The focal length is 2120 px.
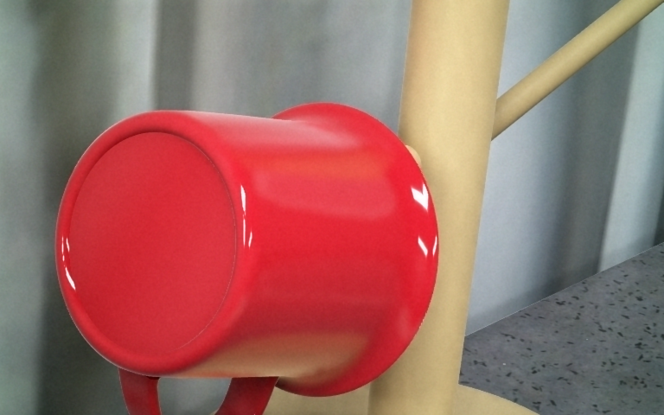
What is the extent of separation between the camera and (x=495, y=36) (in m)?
0.538

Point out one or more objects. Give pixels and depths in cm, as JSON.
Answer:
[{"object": "red mug", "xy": [210, 246], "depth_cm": 48.7}]

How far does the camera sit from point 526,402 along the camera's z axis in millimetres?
705

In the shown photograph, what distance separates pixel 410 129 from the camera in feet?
1.812

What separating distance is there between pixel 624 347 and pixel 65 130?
0.775 feet

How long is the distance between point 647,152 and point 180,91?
255 mm

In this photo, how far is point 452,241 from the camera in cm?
56.5

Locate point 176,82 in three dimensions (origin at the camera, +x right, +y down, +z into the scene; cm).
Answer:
(-4.6, -3.7, 62.1)

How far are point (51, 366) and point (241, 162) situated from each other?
174mm

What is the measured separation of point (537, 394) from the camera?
709mm

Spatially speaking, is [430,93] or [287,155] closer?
[287,155]

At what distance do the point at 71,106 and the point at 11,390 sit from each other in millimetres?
92

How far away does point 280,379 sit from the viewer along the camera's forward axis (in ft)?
1.810

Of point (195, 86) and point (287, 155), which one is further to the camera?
point (195, 86)

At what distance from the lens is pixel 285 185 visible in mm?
493

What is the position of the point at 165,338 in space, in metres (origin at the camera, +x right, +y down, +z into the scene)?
(-0.039, 0.031, 0.494)

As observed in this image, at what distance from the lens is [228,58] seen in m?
0.632

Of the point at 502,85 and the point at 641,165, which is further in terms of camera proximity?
the point at 641,165
